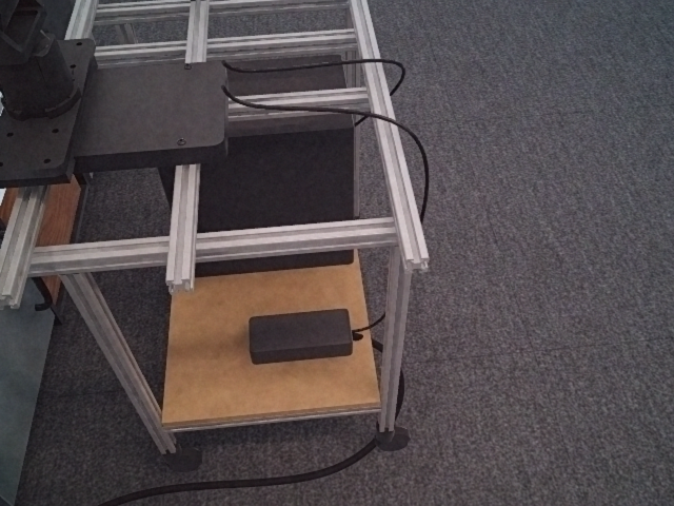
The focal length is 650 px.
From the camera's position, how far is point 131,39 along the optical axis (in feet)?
2.839

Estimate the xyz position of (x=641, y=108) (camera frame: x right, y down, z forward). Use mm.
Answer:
(698, -331, 1478)

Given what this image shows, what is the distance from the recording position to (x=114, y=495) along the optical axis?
939 mm

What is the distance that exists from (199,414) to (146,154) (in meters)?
0.381

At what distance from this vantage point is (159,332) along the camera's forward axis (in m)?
1.116

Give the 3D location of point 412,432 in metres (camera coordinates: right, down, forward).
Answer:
(0.116, 0.276, 0.992)

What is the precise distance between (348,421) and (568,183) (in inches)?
27.15

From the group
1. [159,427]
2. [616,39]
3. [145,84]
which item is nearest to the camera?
[145,84]

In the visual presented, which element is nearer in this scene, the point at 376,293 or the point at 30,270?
the point at 30,270

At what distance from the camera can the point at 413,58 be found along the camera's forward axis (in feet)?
5.307

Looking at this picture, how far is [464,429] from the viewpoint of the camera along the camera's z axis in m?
0.994

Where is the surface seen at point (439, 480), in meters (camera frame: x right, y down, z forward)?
(0.150, 0.332, 0.945)

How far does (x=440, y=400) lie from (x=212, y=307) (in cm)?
38.9

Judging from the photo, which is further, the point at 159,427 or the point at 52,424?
the point at 52,424

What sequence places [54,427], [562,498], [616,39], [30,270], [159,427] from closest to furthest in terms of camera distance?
1. [30,270]
2. [159,427]
3. [562,498]
4. [54,427]
5. [616,39]

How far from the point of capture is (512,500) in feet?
3.033

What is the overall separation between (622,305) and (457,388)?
347 mm

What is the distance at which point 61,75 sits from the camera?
23.07 inches

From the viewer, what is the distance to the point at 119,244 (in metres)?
0.580

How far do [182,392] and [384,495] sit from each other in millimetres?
329

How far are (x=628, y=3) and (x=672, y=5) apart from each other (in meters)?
0.116

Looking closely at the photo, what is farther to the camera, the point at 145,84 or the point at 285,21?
the point at 285,21

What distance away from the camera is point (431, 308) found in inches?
44.78
